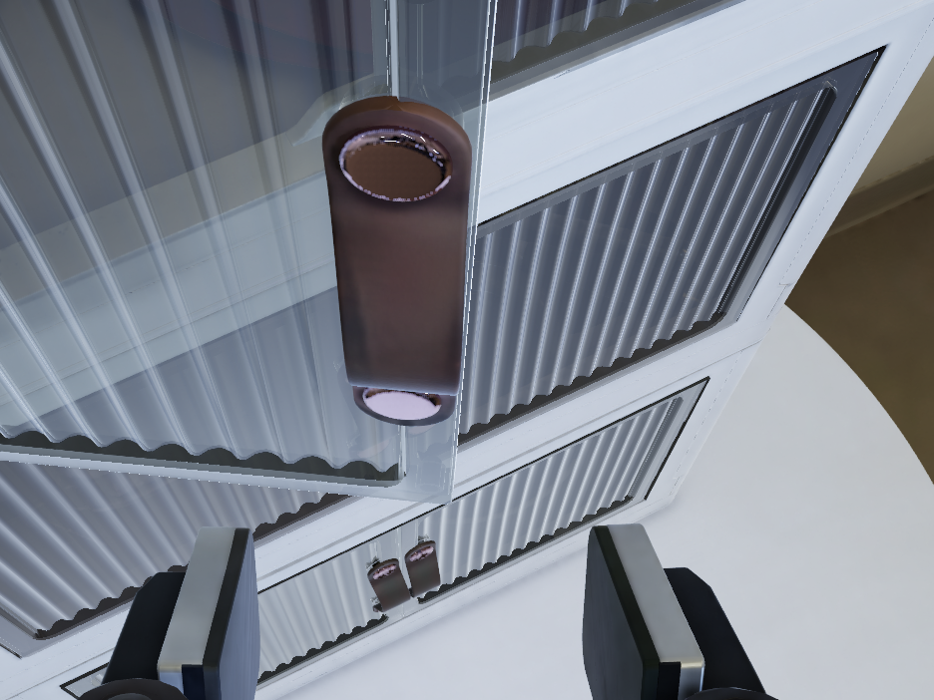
Is it an upward or downward move in the gripper's image to point at the surface at (427, 131)?
Up

how far is the surface at (879, 61) off the gripper centerline, left or right?
Right: 167 millimetres

Fingertips: closer than 31 millimetres to the surface at (374, 256)? Return a boolean.
False

